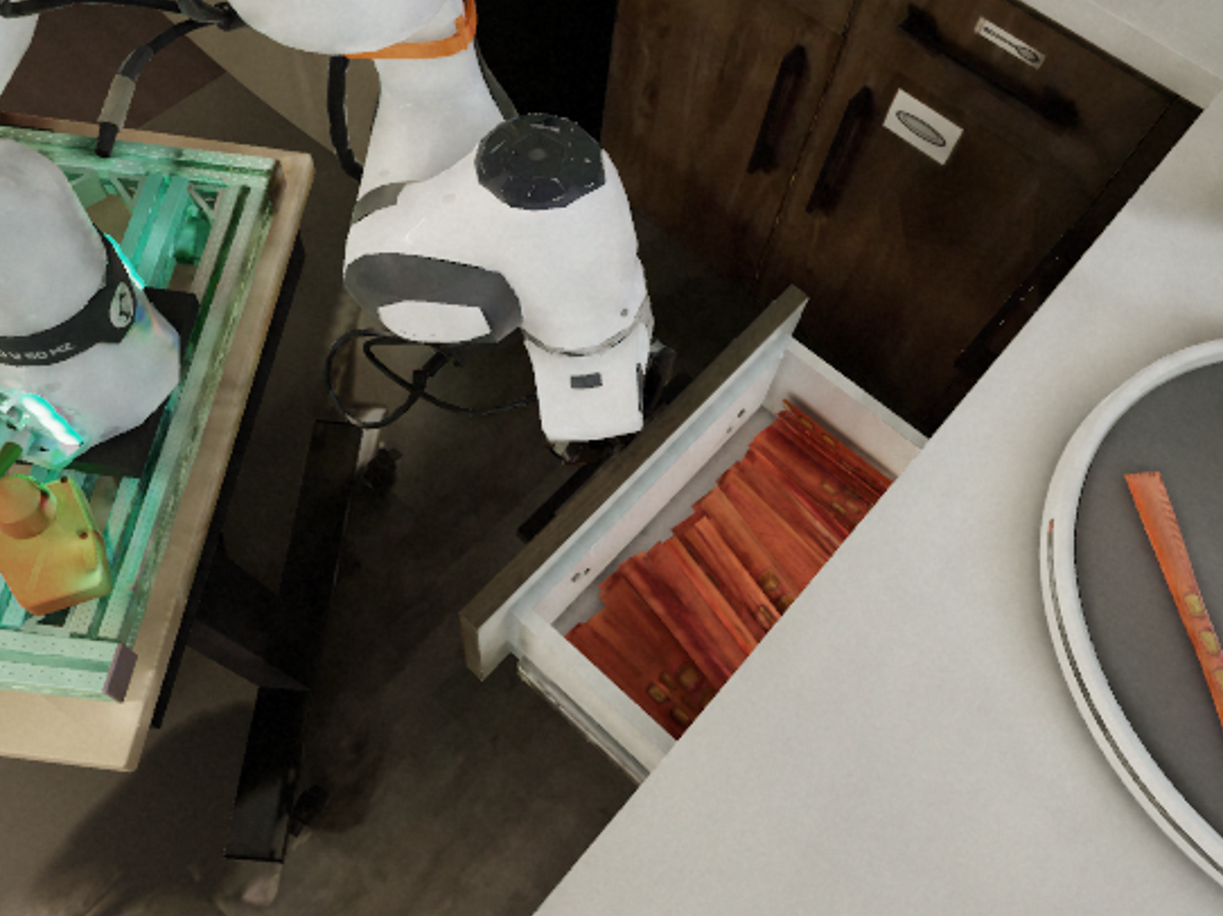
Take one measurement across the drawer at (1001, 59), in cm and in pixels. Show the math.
Real span: about 14.7 cm
Edges: (968, 114), (1033, 7)
Span in pixels = sqrt((1033 - 968)^2 + (114 - 7)^2) = 125 px
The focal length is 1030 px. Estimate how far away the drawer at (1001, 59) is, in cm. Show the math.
Distance from the camera = focal length * real span / span in pixels = 1030 * 14.7 / 125 = 121.1 cm
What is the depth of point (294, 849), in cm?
140.9
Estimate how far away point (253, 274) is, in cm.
97.2
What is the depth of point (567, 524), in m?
0.779
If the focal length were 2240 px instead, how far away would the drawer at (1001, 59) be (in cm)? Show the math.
Distance from the camera = focal length * real span / span in pixels = 2240 * 14.7 / 125 = 263.4 cm
